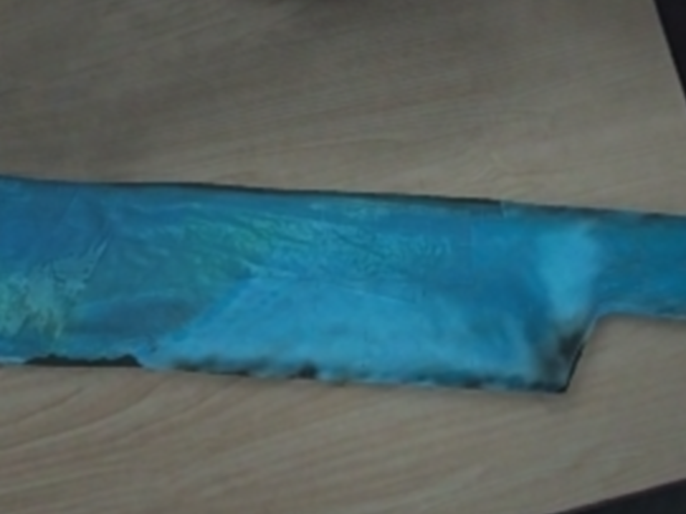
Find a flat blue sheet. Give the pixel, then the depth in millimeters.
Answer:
(267,244), 1625 millimeters

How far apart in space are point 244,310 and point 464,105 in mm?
189

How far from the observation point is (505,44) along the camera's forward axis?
1.667 meters

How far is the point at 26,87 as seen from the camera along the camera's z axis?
166.2 centimetres

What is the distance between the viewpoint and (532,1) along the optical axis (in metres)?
1.676

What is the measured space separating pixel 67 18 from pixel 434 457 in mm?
361

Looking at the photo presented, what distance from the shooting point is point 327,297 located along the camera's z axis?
63.50 inches

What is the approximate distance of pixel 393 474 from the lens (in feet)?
5.190

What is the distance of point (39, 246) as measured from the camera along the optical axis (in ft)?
5.331

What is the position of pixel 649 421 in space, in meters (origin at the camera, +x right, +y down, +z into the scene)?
(0.181, 0.097, 1.590)

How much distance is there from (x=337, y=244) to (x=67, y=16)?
227 mm

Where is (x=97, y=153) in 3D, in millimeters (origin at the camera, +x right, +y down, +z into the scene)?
(-150, -64, 1648)

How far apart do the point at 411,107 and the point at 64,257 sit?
0.231 m

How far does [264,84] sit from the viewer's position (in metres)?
1.661

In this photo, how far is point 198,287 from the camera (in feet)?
5.303
